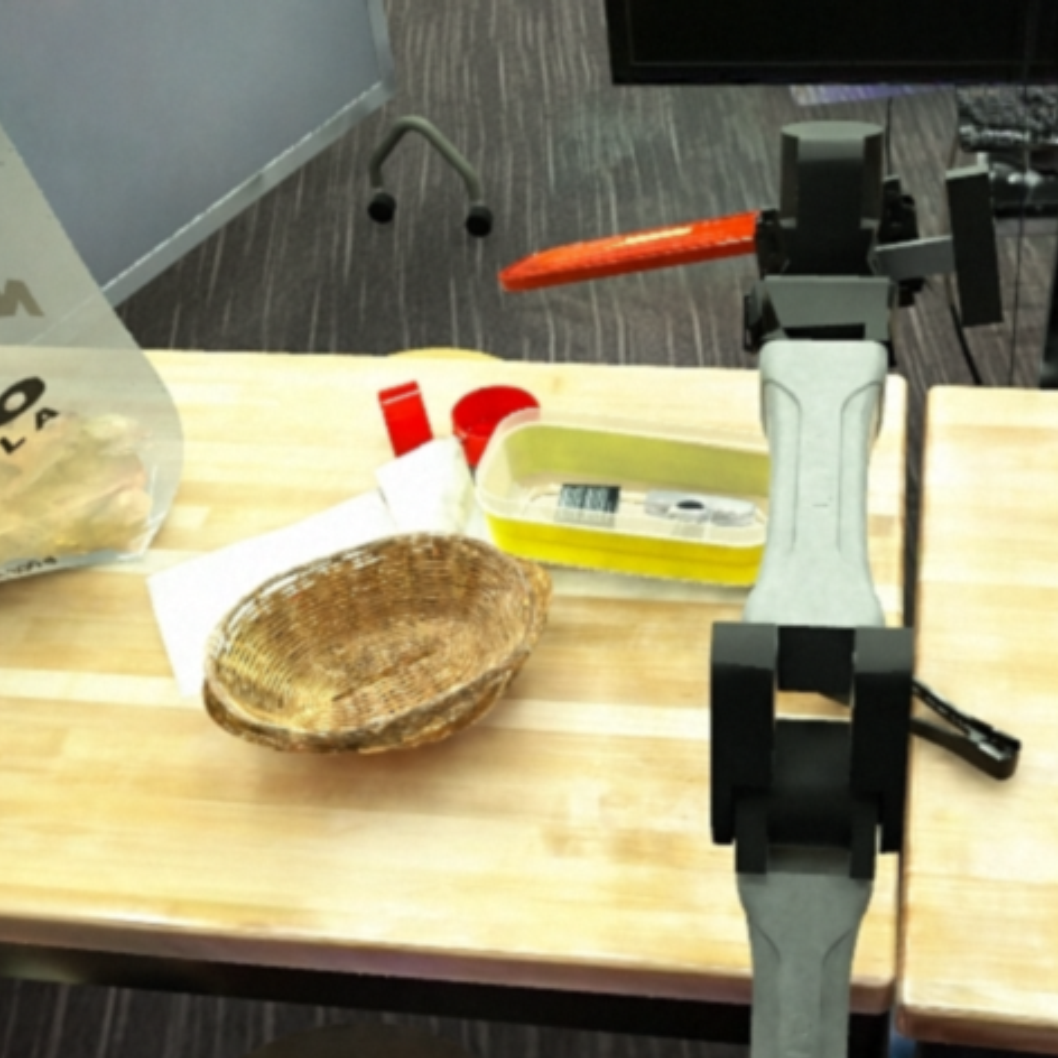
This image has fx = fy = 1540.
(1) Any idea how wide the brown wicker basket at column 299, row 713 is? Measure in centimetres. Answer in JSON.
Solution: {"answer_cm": 22.7}
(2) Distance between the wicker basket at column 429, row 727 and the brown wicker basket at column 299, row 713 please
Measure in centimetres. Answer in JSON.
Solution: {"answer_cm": 11.3}
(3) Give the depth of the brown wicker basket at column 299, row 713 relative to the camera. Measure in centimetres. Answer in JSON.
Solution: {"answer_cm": 106.3}
